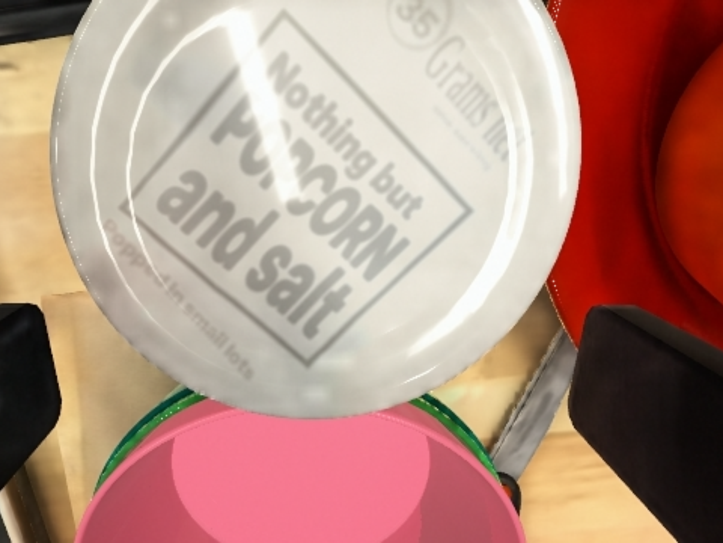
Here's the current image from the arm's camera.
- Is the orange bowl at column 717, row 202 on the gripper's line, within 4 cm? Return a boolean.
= false
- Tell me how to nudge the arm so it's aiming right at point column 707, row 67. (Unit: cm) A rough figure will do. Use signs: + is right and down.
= [11, -5]
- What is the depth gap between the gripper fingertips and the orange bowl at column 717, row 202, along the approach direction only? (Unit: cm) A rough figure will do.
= 3
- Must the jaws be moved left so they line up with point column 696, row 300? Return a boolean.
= false
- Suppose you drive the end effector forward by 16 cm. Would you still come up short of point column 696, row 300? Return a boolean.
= false
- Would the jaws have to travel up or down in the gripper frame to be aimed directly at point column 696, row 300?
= down
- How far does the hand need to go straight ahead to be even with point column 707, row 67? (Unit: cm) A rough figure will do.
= 6
